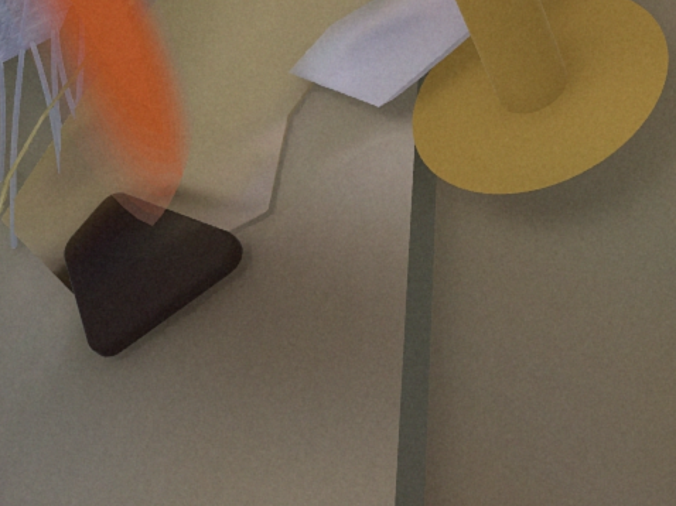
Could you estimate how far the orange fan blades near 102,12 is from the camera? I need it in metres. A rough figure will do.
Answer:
0.23 m
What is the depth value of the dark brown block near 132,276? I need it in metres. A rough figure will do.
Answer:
0.33 m
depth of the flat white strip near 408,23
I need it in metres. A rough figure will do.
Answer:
0.32 m
